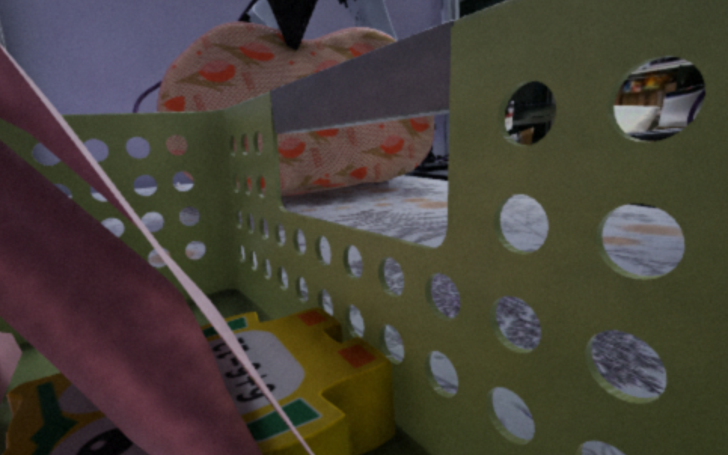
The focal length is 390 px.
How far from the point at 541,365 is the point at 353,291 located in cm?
4.9

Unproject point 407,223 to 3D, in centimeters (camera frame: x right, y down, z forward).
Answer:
(3.5, -0.3, 31.1)

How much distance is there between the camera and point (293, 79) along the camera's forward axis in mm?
430

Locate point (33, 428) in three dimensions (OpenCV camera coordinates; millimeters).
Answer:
(-58, 35, 67)

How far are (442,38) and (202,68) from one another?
0.408 m

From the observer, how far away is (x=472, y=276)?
65 mm

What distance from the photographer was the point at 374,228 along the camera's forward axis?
0.997 ft

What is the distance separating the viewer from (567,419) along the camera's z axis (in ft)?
0.179

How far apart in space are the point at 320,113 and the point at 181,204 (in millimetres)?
98

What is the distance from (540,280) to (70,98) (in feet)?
3.504

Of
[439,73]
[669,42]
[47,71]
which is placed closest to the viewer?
[669,42]

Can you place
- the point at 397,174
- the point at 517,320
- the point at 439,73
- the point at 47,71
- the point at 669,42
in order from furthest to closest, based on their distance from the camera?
the point at 47,71 → the point at 397,174 → the point at 517,320 → the point at 439,73 → the point at 669,42

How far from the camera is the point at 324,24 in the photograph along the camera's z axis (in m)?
1.001

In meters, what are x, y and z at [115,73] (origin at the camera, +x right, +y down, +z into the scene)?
(-0.556, -0.345, 0.859)

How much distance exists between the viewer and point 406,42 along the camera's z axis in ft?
0.233

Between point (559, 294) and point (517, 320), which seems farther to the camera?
point (517, 320)

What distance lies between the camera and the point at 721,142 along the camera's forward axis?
0.038m

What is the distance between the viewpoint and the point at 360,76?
83 millimetres

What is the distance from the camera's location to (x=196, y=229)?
0.172 meters

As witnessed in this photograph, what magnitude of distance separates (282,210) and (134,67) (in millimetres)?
959

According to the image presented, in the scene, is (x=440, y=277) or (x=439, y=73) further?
(x=440, y=277)

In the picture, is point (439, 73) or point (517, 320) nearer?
point (439, 73)

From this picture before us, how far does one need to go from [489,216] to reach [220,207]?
0.142 m
